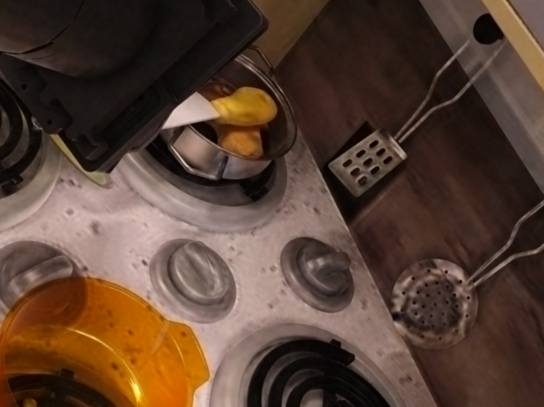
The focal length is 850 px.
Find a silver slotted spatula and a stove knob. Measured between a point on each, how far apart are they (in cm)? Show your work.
Silver slotted spatula: at (359, 189), depth ≈ 54.5 cm
Stove knob: at (199, 269), depth ≈ 46.9 cm
Gap across the image ≈ 11.0 cm
Depth gap = 54.5 - 46.9 = 7.6 cm
Total distance = √(gap across the image² + depth gap²) = √(11.0² + 7.6²) = 13.4 cm
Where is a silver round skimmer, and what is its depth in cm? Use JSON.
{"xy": [414, 270], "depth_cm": 51.4}
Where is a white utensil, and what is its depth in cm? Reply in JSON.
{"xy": [196, 107], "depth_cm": 49.6}
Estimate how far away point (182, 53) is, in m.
0.345
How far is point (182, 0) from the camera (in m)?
0.336
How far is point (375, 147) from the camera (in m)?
0.544
